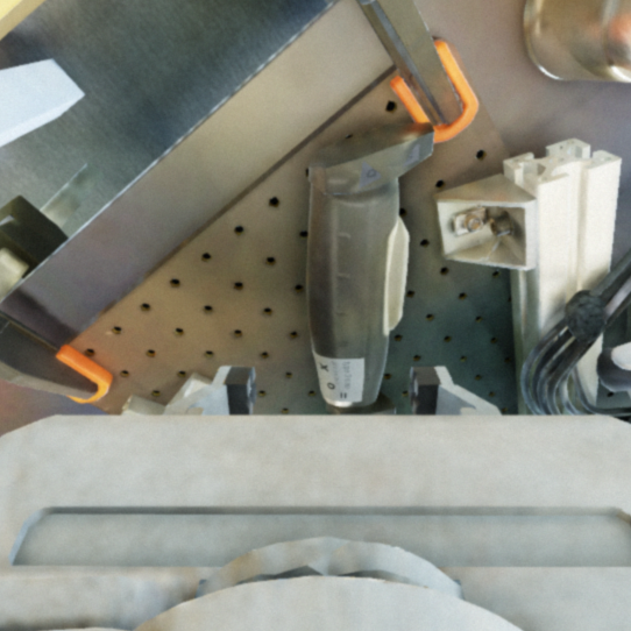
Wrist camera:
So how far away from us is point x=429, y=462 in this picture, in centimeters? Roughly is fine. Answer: Somewhere near 12 cm.
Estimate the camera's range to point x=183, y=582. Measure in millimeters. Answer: Looks like 89 mm.
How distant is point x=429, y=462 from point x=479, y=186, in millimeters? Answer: It's about 162 mm.
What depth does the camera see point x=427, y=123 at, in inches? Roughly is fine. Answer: About 8 in from the camera.
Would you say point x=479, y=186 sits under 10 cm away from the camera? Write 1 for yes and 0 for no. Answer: 0
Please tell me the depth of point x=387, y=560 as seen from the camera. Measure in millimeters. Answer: Looks like 80 mm.
